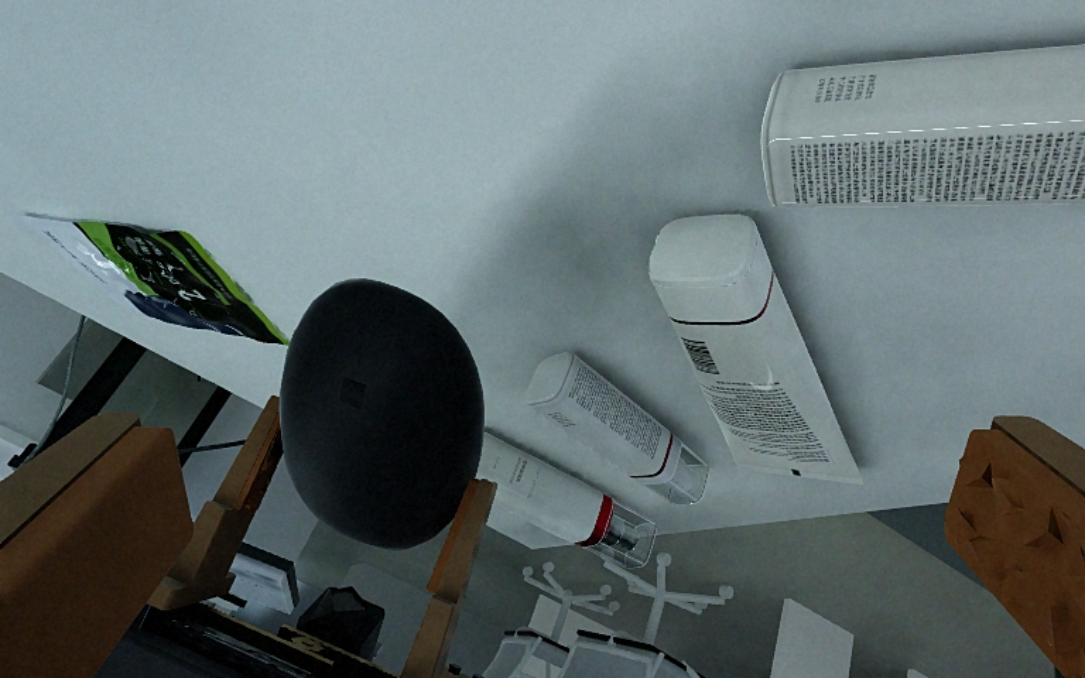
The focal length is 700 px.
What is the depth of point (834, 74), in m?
0.17
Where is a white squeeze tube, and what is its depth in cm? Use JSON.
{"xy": [750, 390], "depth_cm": 27.3}
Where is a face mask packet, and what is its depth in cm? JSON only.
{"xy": [109, 257], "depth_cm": 46.0}
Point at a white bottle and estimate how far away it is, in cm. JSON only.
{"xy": [582, 393], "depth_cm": 35.0}
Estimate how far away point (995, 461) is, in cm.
6.1
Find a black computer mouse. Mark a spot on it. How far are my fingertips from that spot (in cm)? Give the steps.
Where the fingertips would meet: pixel (568, 481), depth ≈ 6.6 cm
Black computer mouse: pixel (394, 485), depth ≈ 18.9 cm
Ahead = object depth − fingertip depth = 18.9 − 6.6 = 12.3 cm
Right of the fingertips ≈ -4.3 cm
Down from the fingertips ≈ 2.6 cm
Distance = √(ahead² + right² + down²) = √(12.3² + (-4.3)² + 2.6²) = 13.3 cm
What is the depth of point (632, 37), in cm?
19.7
